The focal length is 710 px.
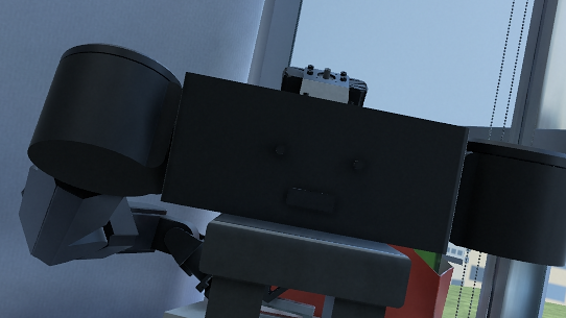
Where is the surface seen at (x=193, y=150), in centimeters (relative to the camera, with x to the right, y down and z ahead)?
(-7.8, -0.7, 62.9)

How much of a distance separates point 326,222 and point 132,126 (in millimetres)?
191

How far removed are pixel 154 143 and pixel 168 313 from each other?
55.0 centimetres

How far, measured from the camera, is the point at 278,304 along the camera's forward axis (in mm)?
1219

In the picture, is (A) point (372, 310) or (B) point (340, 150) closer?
(A) point (372, 310)

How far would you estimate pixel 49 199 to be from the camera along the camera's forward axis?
778mm

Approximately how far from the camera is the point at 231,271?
1.736 ft

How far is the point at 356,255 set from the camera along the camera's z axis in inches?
20.90

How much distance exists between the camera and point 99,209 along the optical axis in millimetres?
799

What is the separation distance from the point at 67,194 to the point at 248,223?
265 mm

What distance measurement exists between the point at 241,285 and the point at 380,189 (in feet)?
0.538

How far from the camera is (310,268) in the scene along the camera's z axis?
0.530 metres

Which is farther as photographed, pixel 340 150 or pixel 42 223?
pixel 42 223

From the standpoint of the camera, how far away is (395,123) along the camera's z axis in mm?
632

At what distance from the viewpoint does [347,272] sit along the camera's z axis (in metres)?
0.530

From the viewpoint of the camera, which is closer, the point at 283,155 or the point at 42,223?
the point at 283,155

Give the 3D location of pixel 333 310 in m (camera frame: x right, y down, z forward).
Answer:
(0.039, 0.115, 0.540)

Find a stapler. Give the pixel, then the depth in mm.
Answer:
(306, 313), 1214 mm
